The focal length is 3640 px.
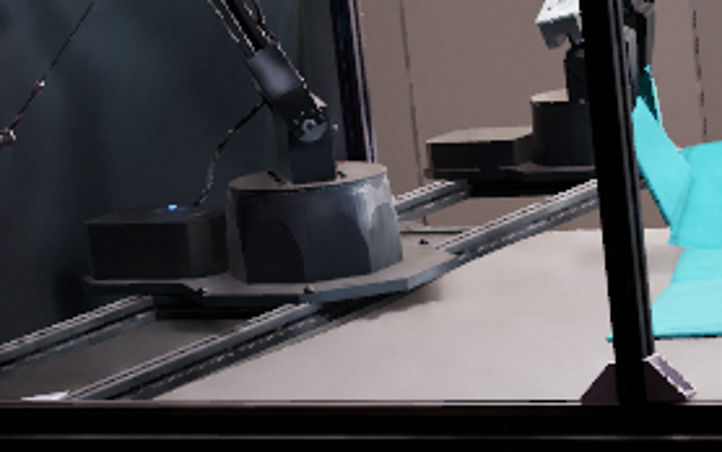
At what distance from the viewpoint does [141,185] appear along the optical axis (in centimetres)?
299.7

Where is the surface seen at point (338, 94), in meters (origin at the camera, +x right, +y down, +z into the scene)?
(-0.019, -0.115, 3.202)

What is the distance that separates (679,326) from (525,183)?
0.761 m

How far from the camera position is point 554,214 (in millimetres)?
3109

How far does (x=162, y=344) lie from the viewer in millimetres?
2743

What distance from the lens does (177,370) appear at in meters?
2.574

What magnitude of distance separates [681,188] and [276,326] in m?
0.358

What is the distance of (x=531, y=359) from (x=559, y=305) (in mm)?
205

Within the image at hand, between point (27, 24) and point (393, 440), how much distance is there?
680 mm

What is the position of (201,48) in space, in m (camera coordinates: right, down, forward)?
(-0.131, -0.146, 3.010)

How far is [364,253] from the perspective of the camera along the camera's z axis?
278.2cm

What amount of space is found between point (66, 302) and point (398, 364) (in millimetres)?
480

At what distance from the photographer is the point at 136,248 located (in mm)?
2865

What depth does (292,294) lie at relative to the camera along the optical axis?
2733 mm

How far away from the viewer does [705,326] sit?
8.317 ft

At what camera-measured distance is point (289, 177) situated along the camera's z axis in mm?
2801

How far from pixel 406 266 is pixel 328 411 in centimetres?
48.0

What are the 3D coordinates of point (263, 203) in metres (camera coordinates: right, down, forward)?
(-0.074, -0.017, 2.778)
